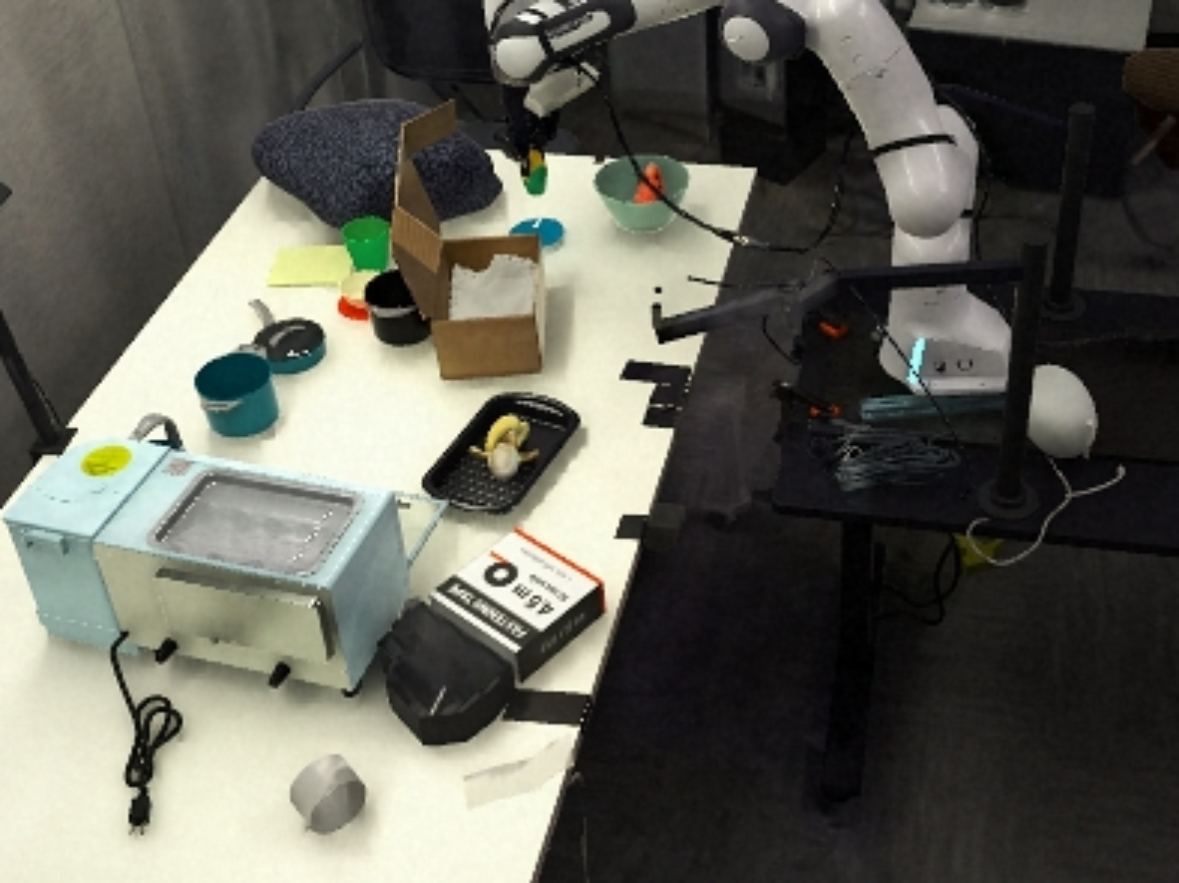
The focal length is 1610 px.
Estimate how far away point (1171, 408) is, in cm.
243.3
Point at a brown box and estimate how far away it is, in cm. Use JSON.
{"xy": [486, 339], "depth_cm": 244.5}
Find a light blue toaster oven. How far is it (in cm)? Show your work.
Pixel: (240, 597)
Endpoints: (94, 646), (439, 499)
Size in pixels = sqrt((439 - 94)^2 + (646 - 499)^2) = 375 px
True size ≈ 47.3 cm
Distance from the camera = focal length * true size / size in pixels = 1610 * 47.3 / 375 = 203.1 cm
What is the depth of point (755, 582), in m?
3.191
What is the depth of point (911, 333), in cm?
238.6
